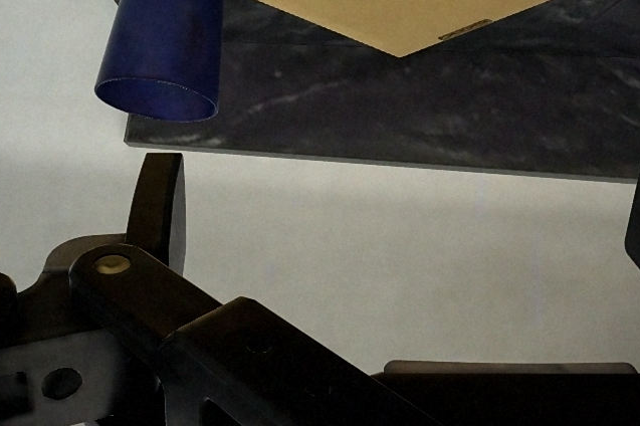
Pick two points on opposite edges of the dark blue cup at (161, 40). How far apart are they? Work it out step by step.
Real size ≈ 7.3 cm
Edge pixels: (112, 26), (220, 58)
Size in the image = sqrt((220 - 112)^2 + (58 - 26)^2) = 113 px
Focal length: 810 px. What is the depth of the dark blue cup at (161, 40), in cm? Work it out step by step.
Depth = focal length * real size / size in the image = 810 * 7.3 / 113 = 52.3 cm
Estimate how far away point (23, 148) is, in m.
0.75
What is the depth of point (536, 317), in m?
0.61
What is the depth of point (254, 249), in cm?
67.4
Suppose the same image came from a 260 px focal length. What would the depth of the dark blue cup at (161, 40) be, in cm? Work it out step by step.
Depth = focal length * real size / size in the image = 260 * 7.3 / 113 = 16.8 cm
